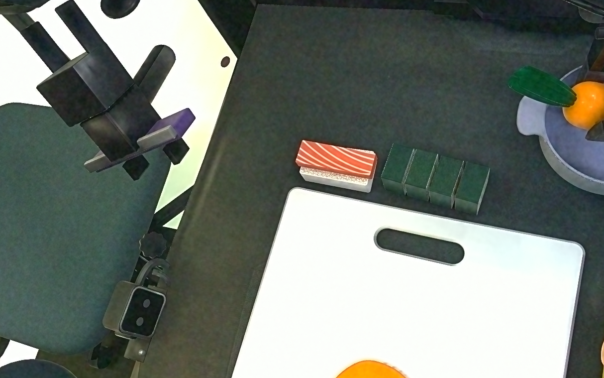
Query: Let me check the distance from the toy salmon slice at (348,162) to the spot at (410,235). [cm] Return JSON.
Result: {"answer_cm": 9.1}
Query: what is distance of the sushi slice at (472,178) to the camera
[cm] Return JSON.
Result: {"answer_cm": 46.5}
Query: how far the spot at (500,276) from the sushi slice at (472,178)
[cm] Return JSON.
Result: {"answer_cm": 8.9}
Query: What is the depth value of the toy salmon slice at (348,162) (cm)? Return JSON.
Result: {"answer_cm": 50.7}
Query: How much is the distance from the spot at (385,277) to the spot at (476,232) (cm)? Return JSON.
Result: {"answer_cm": 9.2}
Query: Is the spot at (476,232) at less than 100cm from the camera? Return JSON.
Result: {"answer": true}
Query: What's the camera's distance to the spot at (410,235) (cm)? Return JSON.
Result: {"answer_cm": 49.9}
